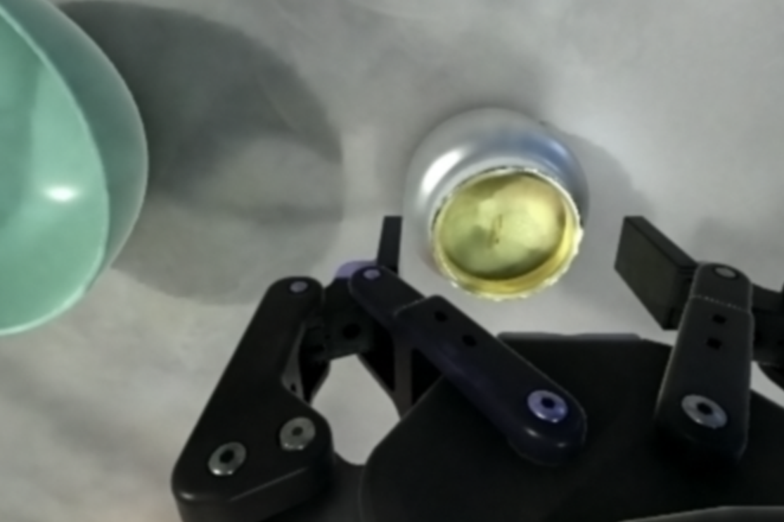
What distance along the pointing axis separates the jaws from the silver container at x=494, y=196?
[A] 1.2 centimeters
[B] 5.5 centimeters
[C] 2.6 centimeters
A
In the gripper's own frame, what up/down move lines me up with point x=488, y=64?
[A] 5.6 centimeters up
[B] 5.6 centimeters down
A
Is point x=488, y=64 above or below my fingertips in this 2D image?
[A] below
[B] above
B
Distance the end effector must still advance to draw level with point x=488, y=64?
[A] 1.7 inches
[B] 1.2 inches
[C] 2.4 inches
C
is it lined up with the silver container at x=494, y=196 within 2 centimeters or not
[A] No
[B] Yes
B
